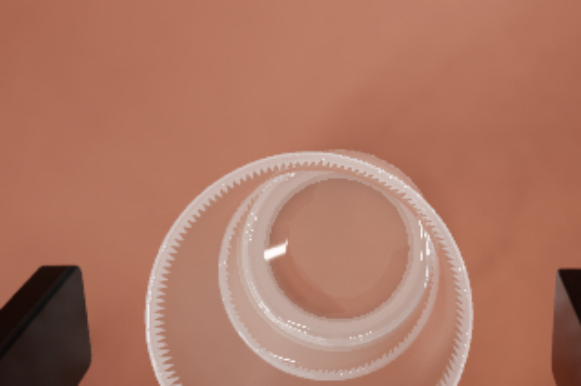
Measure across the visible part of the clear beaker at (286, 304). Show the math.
Real span ≈ 5.8 cm
Opposite edges: (146, 304), (471, 304)
Apparent span = 471 − 146 = 325 px
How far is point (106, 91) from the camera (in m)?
0.217
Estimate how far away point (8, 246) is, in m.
0.216
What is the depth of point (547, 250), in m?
0.218
